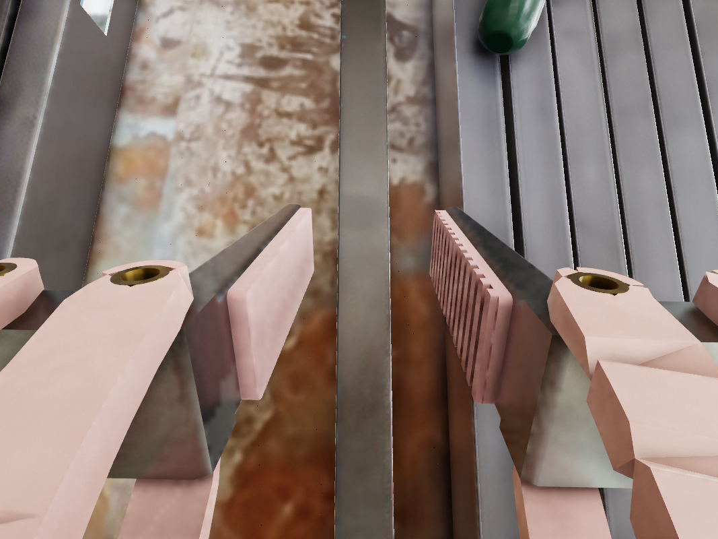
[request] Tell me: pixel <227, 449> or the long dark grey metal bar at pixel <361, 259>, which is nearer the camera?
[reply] The long dark grey metal bar at pixel <361, 259>
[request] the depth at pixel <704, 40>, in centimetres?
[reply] Around 15.2 centimetres
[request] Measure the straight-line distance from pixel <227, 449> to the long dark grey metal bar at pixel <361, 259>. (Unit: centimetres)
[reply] Around 9.9 centimetres
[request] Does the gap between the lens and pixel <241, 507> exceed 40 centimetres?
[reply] No
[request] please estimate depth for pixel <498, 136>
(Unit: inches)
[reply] Around 5.6 inches
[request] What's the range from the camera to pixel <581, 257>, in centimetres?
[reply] Around 13.4 centimetres
